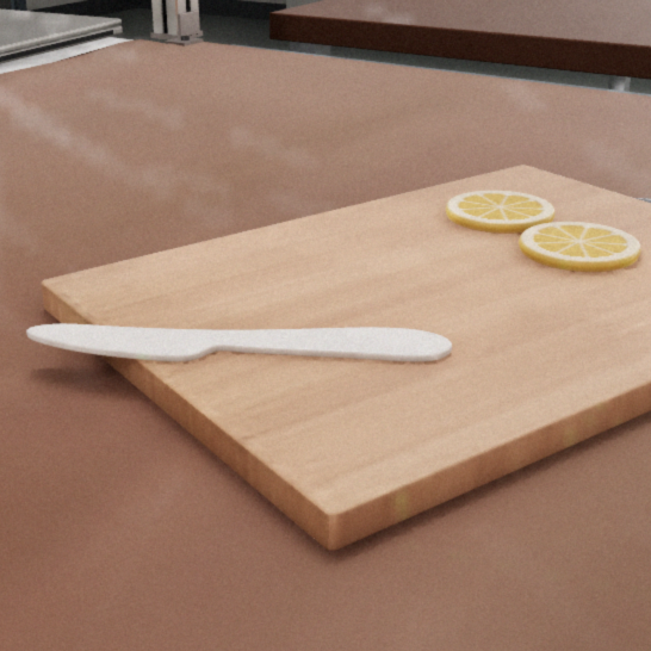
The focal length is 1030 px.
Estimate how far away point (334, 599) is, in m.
0.308
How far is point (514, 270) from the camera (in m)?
0.500
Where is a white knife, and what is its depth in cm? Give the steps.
Pixel: (142, 338)
Edge pixels: (39, 342), (451, 347)
Span in the image = √((451 − 39)² + (347 − 342)²) = 412 px
True span ≈ 17.1 cm
Distance = focal length × true span / span in the image = 1030 × 17.1 / 412 = 42.8 cm
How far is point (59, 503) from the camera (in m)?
0.355
